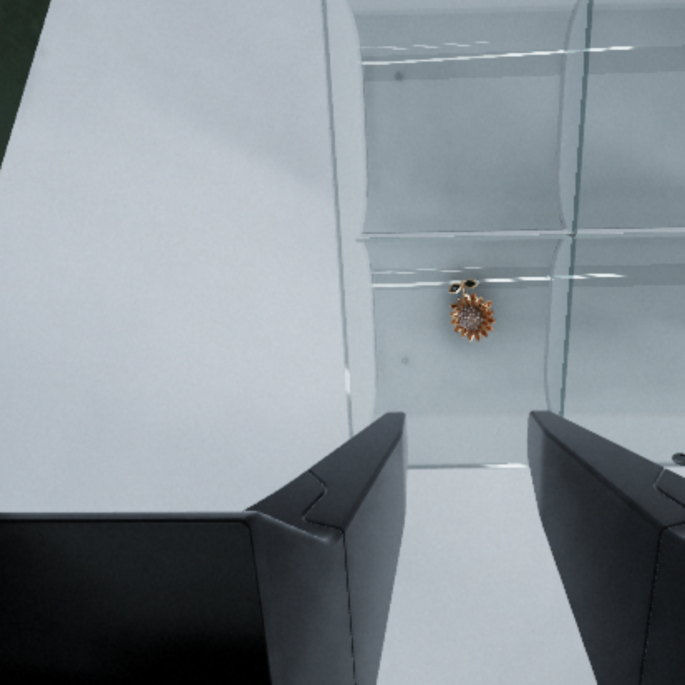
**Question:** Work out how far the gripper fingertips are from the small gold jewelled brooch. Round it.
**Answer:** About 6 cm straight-line.

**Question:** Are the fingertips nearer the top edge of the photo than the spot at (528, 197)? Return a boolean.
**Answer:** False.

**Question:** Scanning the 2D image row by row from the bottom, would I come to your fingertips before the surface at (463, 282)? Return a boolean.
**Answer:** True.

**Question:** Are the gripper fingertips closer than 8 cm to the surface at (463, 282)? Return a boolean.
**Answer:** True

